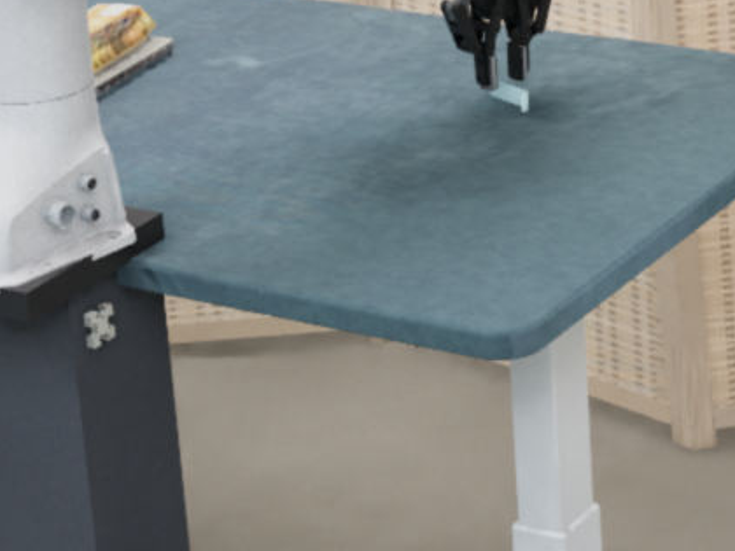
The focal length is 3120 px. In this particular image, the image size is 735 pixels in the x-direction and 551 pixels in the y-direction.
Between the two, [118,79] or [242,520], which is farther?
[242,520]

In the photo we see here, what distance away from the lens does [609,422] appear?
163.74 inches

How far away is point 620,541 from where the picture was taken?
3.844 metres

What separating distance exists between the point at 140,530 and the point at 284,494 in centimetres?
110.0

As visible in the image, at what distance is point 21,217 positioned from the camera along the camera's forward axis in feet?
8.975

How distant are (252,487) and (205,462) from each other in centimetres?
10.5

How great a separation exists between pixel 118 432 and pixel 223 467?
1.239 metres

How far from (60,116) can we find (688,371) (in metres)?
1.460

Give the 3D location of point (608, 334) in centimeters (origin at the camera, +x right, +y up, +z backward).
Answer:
(31.9, -7.9, -412.0)

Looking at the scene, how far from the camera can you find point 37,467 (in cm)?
288.0

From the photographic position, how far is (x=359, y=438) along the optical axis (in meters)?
4.168

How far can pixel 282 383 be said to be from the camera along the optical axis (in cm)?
434.6

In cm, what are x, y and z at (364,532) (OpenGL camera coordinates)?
(-0.3, -32.3, -391.4)

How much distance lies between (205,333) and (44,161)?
1.688 metres

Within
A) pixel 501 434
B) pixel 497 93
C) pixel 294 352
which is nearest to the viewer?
pixel 497 93

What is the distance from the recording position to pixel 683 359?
402.1cm

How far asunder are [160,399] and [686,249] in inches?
47.66

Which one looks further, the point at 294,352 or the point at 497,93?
the point at 294,352

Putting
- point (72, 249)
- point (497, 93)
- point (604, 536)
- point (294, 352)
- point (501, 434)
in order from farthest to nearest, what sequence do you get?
1. point (294, 352)
2. point (501, 434)
3. point (604, 536)
4. point (497, 93)
5. point (72, 249)

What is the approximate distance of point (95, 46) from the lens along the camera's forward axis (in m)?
3.262

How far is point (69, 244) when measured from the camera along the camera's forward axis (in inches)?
109.70

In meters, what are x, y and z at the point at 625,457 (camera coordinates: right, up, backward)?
(0.337, -0.237, -4.059)

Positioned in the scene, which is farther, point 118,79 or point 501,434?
point 501,434
